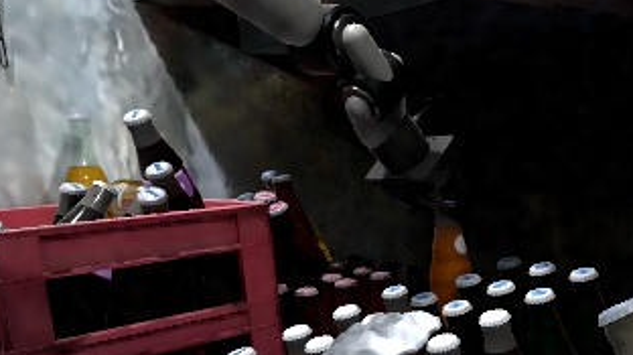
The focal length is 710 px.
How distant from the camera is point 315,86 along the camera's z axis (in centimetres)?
141.9

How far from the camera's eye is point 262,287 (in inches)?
35.07

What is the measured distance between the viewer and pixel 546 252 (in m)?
1.317

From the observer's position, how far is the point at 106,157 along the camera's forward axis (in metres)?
1.228

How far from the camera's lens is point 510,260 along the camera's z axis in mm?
807

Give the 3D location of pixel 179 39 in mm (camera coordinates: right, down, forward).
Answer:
(-204, -215, 1291)

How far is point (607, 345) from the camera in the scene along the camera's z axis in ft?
2.240

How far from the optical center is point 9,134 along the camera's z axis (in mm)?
1163

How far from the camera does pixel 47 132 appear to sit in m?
1.188

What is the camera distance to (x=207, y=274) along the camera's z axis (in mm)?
902

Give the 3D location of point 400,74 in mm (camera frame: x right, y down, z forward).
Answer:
(87, -101, 727)
